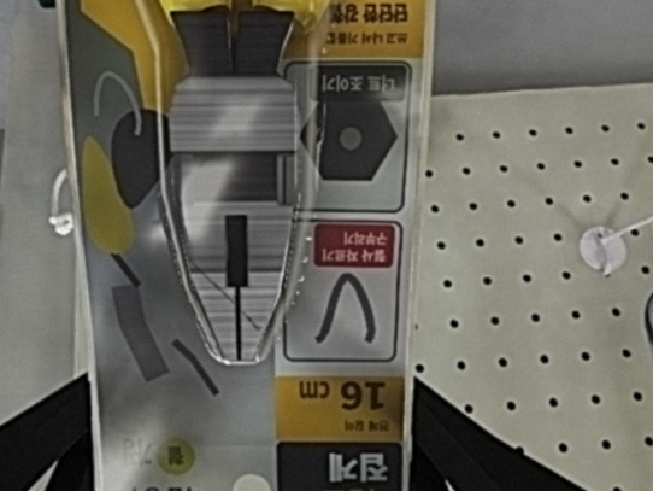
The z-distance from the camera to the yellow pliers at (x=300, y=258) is 96 mm.
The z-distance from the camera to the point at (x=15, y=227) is 360 mm.
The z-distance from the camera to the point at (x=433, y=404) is 96 mm.
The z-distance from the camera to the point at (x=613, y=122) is 417 mm.
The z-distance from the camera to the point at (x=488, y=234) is 373 mm.
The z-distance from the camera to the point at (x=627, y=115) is 421 mm.
